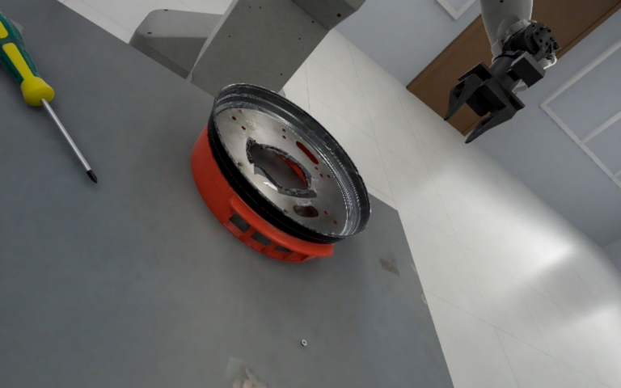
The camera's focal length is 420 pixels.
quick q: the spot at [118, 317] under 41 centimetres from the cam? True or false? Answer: true
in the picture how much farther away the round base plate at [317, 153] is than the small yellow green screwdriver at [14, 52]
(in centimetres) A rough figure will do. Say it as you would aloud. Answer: twenty-four centimetres
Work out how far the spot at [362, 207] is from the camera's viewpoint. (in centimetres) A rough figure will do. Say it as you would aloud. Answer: fifty-seven centimetres
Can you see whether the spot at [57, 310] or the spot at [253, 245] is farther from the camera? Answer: the spot at [253, 245]
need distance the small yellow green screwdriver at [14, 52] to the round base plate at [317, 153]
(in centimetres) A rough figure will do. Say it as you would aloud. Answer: thirty-seven centimetres
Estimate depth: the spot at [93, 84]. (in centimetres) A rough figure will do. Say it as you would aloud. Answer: forty-seven centimetres
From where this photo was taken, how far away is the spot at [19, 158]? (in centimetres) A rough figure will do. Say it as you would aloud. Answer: thirty-five centimetres
